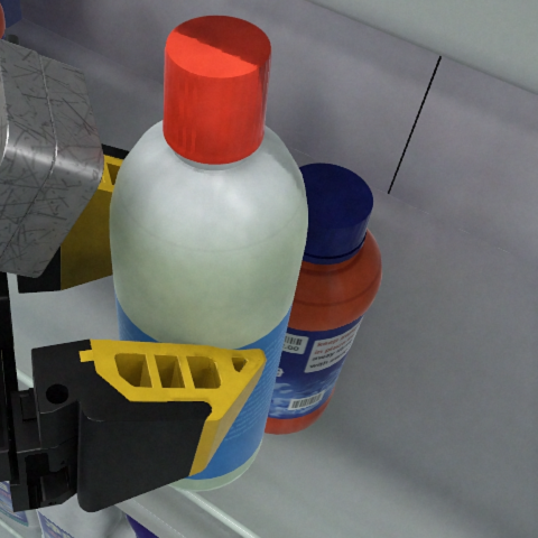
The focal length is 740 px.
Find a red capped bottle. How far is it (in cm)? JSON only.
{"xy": [221, 185], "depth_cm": 19.2}
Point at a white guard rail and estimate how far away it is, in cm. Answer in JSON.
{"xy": [195, 499], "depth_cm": 37.8}
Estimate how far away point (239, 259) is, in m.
0.197
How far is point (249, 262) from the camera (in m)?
0.199
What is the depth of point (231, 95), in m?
0.172
